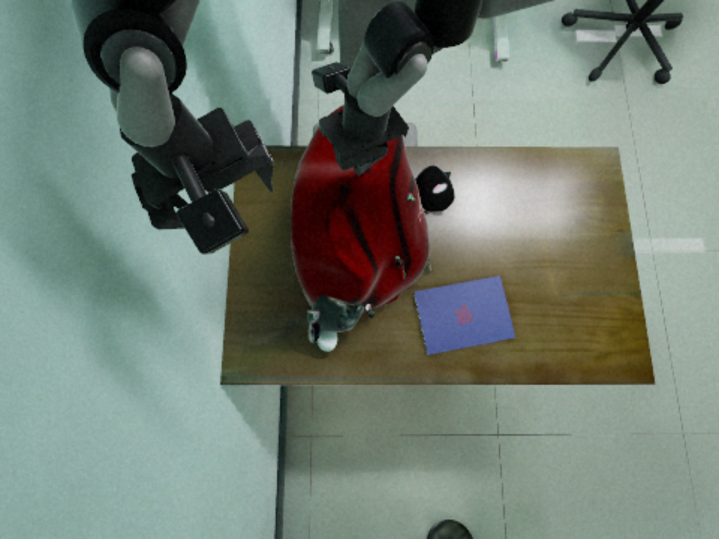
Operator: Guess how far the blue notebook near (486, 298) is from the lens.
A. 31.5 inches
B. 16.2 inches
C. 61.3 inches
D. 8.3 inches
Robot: A
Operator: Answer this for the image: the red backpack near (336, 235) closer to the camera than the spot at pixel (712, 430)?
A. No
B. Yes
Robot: B
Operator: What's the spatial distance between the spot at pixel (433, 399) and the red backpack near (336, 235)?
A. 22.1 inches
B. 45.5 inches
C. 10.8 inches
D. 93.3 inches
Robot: B
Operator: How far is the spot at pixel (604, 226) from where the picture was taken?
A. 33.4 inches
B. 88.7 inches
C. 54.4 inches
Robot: A
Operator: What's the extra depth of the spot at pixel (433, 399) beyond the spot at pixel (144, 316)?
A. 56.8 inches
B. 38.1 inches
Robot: B
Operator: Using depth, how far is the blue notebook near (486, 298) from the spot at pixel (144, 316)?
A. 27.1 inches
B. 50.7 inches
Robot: A
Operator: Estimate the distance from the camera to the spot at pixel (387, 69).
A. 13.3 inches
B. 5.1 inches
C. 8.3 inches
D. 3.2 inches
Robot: A
